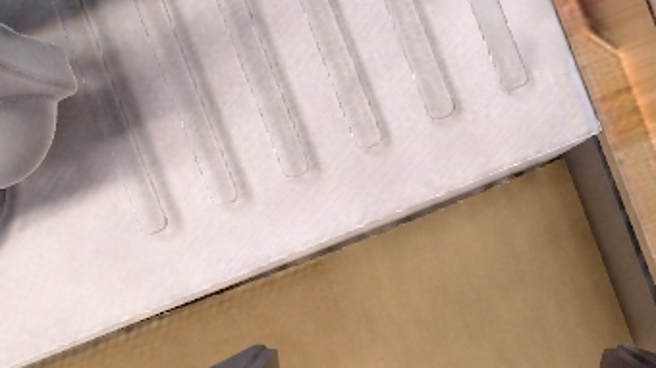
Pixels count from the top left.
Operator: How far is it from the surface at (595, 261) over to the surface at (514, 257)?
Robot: 26 millimeters
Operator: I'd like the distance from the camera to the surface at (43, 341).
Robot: 265 millimeters
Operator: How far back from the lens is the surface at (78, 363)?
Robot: 364 millimeters
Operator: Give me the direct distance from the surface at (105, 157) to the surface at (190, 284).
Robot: 37 millimeters
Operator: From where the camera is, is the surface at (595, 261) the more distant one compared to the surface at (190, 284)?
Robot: yes
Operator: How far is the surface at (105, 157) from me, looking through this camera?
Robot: 264 millimeters
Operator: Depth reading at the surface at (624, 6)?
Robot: 252 millimeters
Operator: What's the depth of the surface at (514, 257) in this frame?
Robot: 343 millimeters
